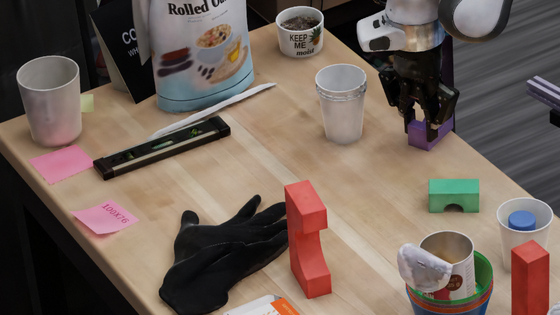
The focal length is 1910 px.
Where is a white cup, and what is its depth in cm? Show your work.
Position in the image: (327, 80)
Edges: (315, 80), (365, 80)
Apparent size = 365 - 315 = 50 px
True size ≈ 7.9 cm
Depth = focal length * true size / apparent size = 1910 * 7.9 / 50 = 301.8 cm
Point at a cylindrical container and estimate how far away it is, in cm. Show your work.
Position in the image: (451, 266)
Edges: (398, 267), (474, 264)
Apparent size = sqrt((474 - 398)^2 + (267 - 264)^2) = 76 px
True size ≈ 10.2 cm
Depth = focal length * true size / apparent size = 1910 * 10.2 / 76 = 256.3 cm
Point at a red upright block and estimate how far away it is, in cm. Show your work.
Position in the image: (536, 284)
Edges: (511, 277), (548, 277)
Apparent size = 548 - 511 = 37 px
True size ≈ 5.0 cm
Depth = focal length * true size / apparent size = 1910 * 5.0 / 37 = 258.1 cm
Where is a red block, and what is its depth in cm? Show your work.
Position in the image: (302, 214)
Edges: (303, 180), (313, 298)
Apparent size = sqrt((313 - 303)^2 + (298 - 180)^2) = 118 px
True size ≈ 16.8 cm
Depth = focal length * true size / apparent size = 1910 * 16.8 / 118 = 271.9 cm
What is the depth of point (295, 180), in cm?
291.3
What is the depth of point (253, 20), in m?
3.785
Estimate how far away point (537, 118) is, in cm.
479.3
